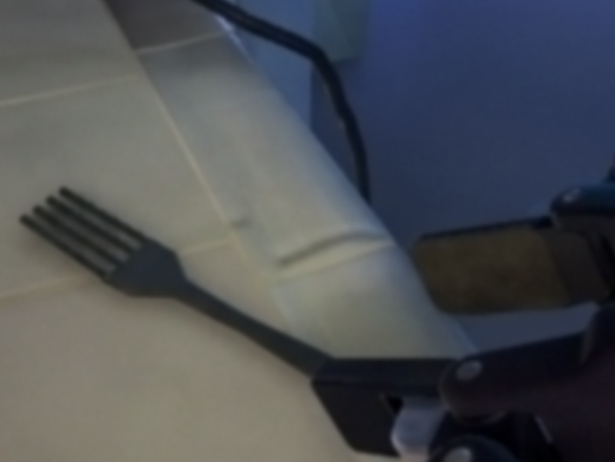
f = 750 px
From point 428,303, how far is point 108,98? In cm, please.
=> approx 16.2 centimeters
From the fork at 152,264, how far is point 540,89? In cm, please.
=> approx 190.8 centimeters
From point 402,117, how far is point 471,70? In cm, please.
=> approx 31.3 centimeters
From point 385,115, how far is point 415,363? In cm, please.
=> approx 176.4 centimeters
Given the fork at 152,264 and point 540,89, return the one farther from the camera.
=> I think point 540,89.
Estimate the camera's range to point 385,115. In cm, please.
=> Its depth is about 186.8 centimeters.
